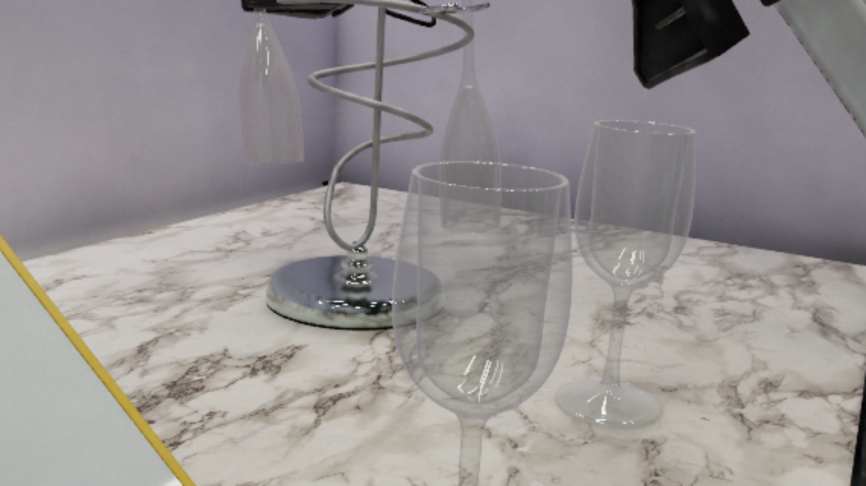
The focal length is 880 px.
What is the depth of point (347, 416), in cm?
53.7
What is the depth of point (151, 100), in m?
0.946
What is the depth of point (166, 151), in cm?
98.1
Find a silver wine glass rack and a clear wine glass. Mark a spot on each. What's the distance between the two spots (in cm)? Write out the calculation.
Silver wine glass rack: at (322, 281), depth ≈ 72.0 cm
Clear wine glass: at (268, 125), depth ≈ 78.2 cm
Offset in the image plane ≈ 15.6 cm
Depth offset = 78.2 - 72.0 = 6.2 cm
Distance = √(offset in the image plane² + depth offset²) = √(15.6² + 6.2²) = 16.8 cm
